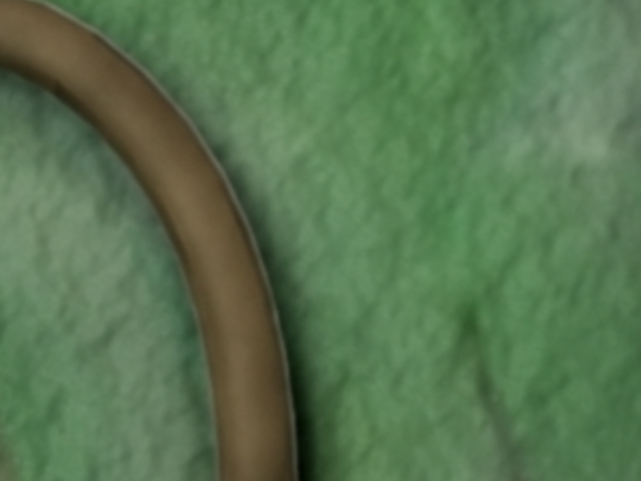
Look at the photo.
Question: At what distance from the camera does point (x=71, y=54) appear?
a) 19.6 cm b) 9.6 cm
Answer: b

Question: At what distance from the camera does point (x=221, y=364) appear?
a) 9.5 cm b) 34.0 cm c) 18.0 cm d) 5.0 cm
Answer: a

Question: At what distance from the camera does point (x=225, y=184) appear?
a) 9.8 cm b) 20.1 cm c) 4.7 cm d) 41.5 cm
Answer: a

Question: At what distance from the camera does point (x=208, y=187) appear?
a) 9.6 cm b) 5.5 cm c) 1.8 cm d) 3.2 cm
Answer: a

Question: At what distance from the camera does point (x=259, y=358) appear?
a) 4.8 cm b) 9.5 cm
Answer: b

